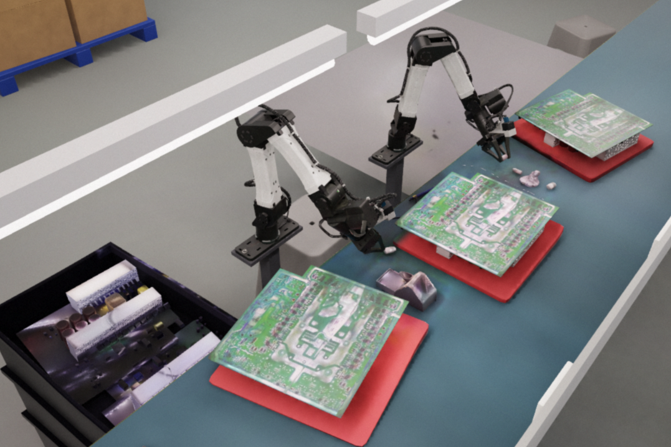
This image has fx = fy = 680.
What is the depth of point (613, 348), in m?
2.701
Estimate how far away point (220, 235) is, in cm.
311.4
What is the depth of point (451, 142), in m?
2.903
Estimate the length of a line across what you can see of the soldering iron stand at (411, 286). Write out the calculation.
Actual size: about 16.2 cm
Endpoints: (385, 271), (434, 299)
Apparent size = sqrt((434 - 385)^2 + (299 - 271)^2) = 56 px
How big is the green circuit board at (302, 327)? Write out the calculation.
Actual size: about 34.3 cm
Endpoints: (250, 304), (375, 360)
Apparent size = sqrt((375 - 250)^2 + (360 - 304)^2) = 137 px
